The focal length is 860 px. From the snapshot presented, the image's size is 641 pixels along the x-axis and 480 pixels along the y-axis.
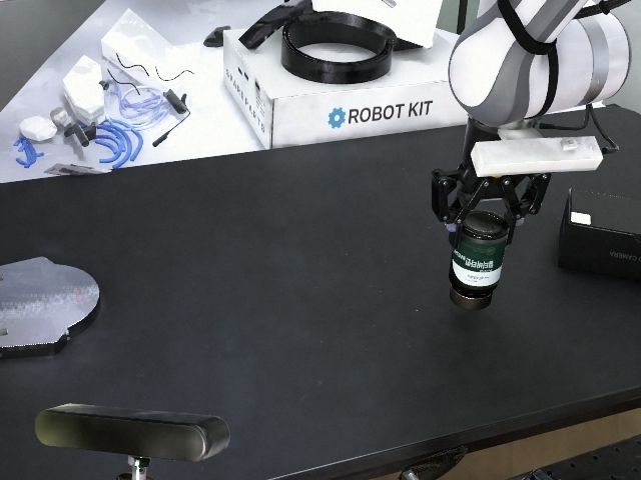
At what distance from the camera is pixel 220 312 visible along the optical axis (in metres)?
1.113

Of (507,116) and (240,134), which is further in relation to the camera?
(240,134)

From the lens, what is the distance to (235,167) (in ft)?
4.683

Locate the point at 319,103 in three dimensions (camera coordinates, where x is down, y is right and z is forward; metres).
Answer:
(-0.236, -0.001, 1.491)

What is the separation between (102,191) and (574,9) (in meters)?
0.839

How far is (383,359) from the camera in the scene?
1055 mm

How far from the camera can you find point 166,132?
154.9 centimetres

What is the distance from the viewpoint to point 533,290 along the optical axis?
3.902 feet

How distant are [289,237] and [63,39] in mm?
1304

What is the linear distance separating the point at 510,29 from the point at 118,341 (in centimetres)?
59.7

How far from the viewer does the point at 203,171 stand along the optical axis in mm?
1411

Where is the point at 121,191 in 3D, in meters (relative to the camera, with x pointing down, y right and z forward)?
(-0.076, -0.309, 1.345)

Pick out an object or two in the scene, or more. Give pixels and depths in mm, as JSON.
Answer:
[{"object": "bottle", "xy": [485, 233], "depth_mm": 1034}, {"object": "black box", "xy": [596, 256], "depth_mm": 1213}, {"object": "black ring", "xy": [339, 29], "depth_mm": 1658}]

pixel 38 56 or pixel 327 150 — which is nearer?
pixel 327 150

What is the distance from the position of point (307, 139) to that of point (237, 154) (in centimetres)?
13.5

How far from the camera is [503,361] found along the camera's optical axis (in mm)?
1064

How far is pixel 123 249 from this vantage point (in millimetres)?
1216

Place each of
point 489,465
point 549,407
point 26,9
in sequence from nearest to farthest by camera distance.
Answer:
point 549,407, point 489,465, point 26,9
